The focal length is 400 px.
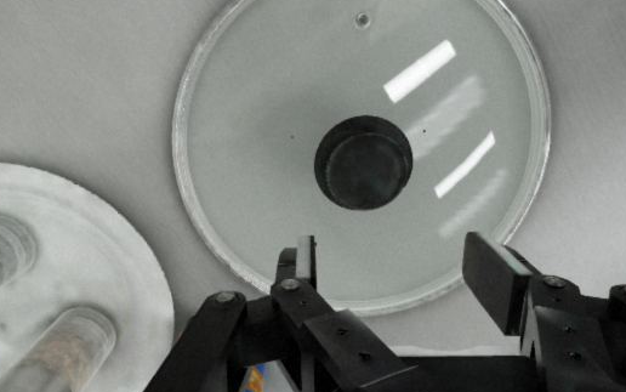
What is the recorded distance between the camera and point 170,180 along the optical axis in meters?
0.284

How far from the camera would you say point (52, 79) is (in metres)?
0.261

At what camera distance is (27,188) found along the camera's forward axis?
26.5cm

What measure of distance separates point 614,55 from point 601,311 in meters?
0.222

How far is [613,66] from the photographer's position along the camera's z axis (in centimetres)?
26.5

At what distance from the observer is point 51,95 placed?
264 mm

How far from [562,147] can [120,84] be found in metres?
0.300

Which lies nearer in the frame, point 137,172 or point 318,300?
point 318,300

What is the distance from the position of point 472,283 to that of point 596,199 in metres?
0.199

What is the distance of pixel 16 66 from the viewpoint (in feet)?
0.846

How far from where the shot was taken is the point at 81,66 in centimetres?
25.9

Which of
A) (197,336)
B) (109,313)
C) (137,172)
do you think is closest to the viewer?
(197,336)

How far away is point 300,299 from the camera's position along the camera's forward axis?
0.110 metres

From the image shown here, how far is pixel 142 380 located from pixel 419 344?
22.4 cm

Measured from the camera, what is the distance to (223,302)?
0.351ft

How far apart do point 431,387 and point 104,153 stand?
0.273 m

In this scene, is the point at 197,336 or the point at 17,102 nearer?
the point at 197,336

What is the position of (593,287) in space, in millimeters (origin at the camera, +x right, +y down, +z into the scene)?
(211, 69, 315)

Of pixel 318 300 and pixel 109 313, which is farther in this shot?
pixel 109 313

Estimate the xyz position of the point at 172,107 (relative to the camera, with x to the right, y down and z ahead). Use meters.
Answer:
(-0.095, -0.060, 0.268)

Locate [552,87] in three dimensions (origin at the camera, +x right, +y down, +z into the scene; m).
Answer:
(0.154, -0.070, 0.268)

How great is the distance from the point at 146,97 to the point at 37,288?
0.180 m

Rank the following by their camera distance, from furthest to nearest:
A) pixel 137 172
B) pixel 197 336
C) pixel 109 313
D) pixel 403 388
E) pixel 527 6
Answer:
pixel 109 313 > pixel 137 172 > pixel 527 6 > pixel 197 336 > pixel 403 388
